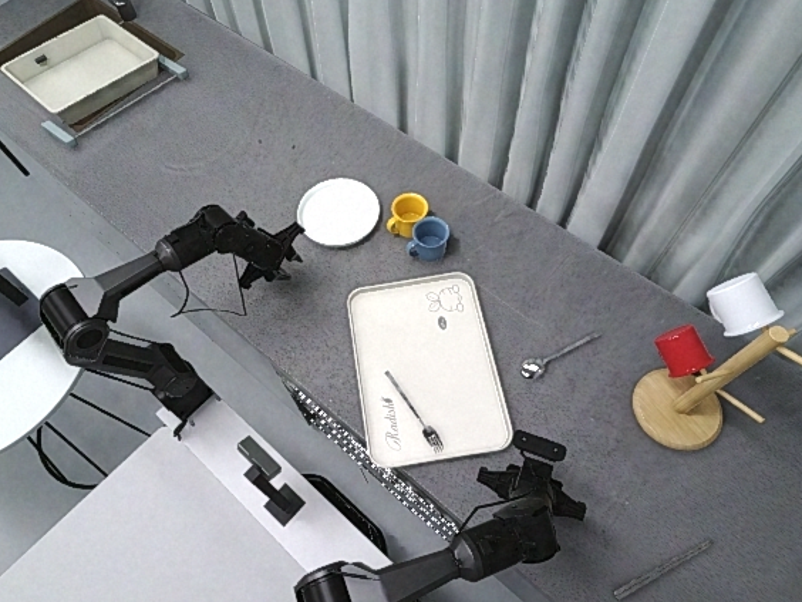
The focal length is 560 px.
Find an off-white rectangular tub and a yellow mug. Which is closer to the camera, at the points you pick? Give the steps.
Off-white rectangular tub: at (107, 64), depth ~ 154.2 cm
Yellow mug: at (405, 202), depth ~ 121.6 cm
Compare the depths: 121.6 < 154.2
Answer: yellow mug
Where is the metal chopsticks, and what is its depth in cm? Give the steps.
Position in the image: (620, 592)
Edges: (615, 595), (713, 543)
Span in the image = sqrt((713 - 615)**2 + (595 - 543)**2) = 111 px
True span ~ 18.5 cm
Depth = focal length * true span / span in the image = 560 * 18.5 / 111 = 93.3 cm
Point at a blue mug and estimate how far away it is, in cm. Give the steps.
Position in the image: (428, 242)
Edges: (422, 259), (436, 217)
Span in the image = sqrt((436 - 422)**2 + (259 - 217)**2) = 44 px
True span ~ 9.0 cm
Depth = focal length * true span / span in the image = 560 * 9.0 / 44 = 114.5 cm
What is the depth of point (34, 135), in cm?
144.2
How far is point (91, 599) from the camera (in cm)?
102.9
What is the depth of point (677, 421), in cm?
99.9
